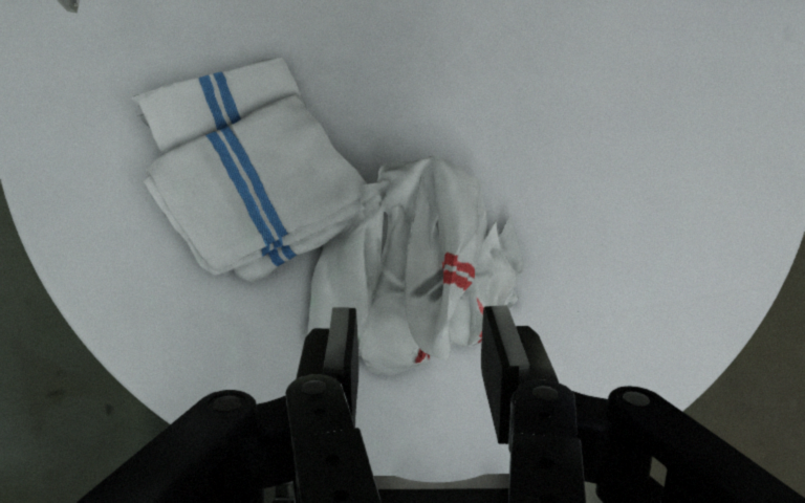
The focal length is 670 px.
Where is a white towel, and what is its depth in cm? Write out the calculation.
Pixel: (437, 242)
Endpoints: (362, 360), (481, 181)
Size in the image = sqrt((481 - 362)^2 + (360 - 181)^2) = 215 px
True size: about 21.3 cm
Distance = focal length * true size / size in the image = 670 * 21.3 / 215 = 66.4 cm
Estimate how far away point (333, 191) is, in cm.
65.0
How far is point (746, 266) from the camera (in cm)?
75.0
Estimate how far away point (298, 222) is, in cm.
64.6
